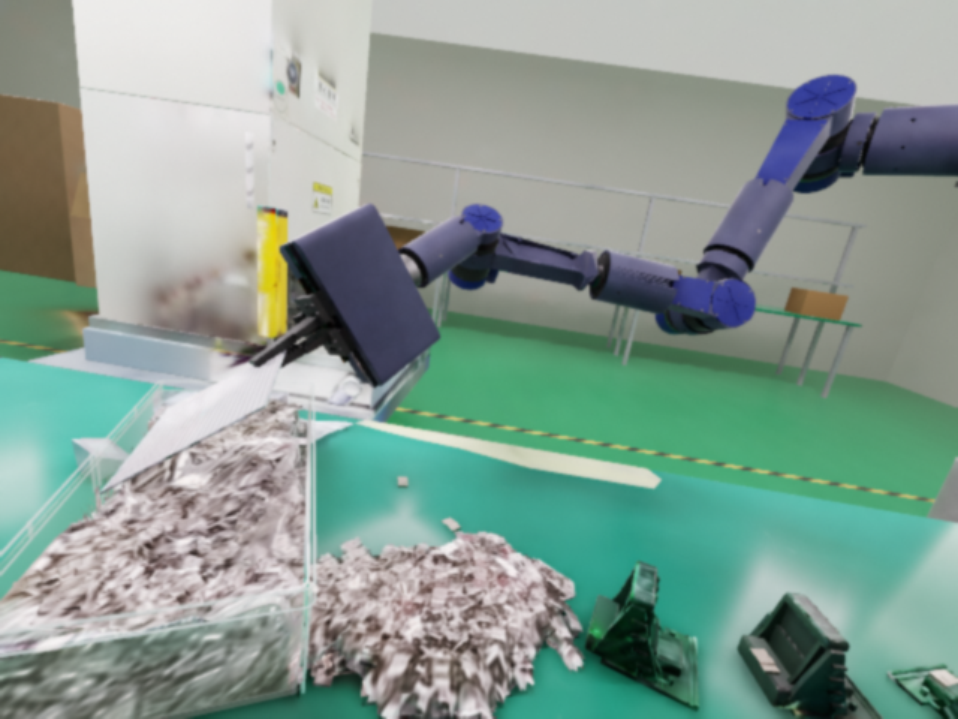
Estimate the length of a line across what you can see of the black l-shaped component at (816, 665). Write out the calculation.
True size: about 6.1 cm
Endpoints: (766, 697), (849, 646)
Size in pixels = sqrt((849 - 766)^2 + (697 - 646)^2) = 97 px
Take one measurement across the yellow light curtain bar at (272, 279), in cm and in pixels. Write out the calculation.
True size: about 18.3 cm
Endpoints: (272, 208), (272, 338)
Size in pixels = 338 - 208 = 130 px
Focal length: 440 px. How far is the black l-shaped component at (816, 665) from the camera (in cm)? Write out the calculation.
Distance = focal length * true size / size in pixels = 440 * 6.1 / 97 = 27.7 cm
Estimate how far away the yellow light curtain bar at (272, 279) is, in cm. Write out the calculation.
Distance = focal length * true size / size in pixels = 440 * 18.3 / 130 = 61.9 cm
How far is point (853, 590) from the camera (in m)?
0.40
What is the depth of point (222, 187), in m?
0.63
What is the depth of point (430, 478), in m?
0.48
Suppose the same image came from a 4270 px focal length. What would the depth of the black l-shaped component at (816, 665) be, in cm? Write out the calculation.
Distance = focal length * true size / size in pixels = 4270 * 6.1 / 97 = 268.5 cm
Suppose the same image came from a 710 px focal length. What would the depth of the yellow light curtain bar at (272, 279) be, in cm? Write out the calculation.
Distance = focal length * true size / size in pixels = 710 * 18.3 / 130 = 99.9 cm
